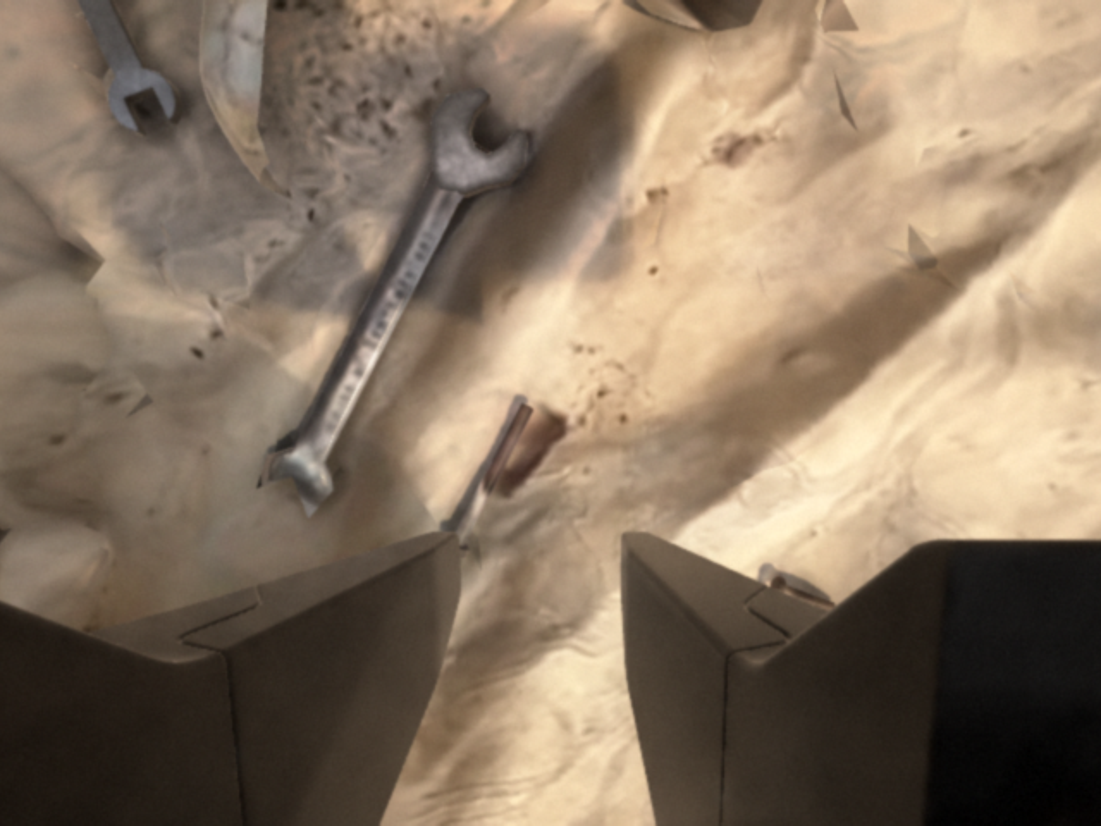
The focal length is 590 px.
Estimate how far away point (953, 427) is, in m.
0.159
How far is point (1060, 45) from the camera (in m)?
0.161
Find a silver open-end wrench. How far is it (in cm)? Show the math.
Pixel: (425, 224)
Edges: (274, 483), (474, 147)
Size in pixels = √((474 - 274)² + (483 - 147)²) = 391 px
Physical size ≈ 10.9 cm
Distance = focal length × physical size / size in pixels = 590 × 10.9 / 391 = 16.4 cm
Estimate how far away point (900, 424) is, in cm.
16.0
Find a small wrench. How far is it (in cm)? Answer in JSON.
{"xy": [129, 81], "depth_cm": 15.7}
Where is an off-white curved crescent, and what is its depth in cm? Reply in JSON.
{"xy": [227, 81], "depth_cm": 14.1}
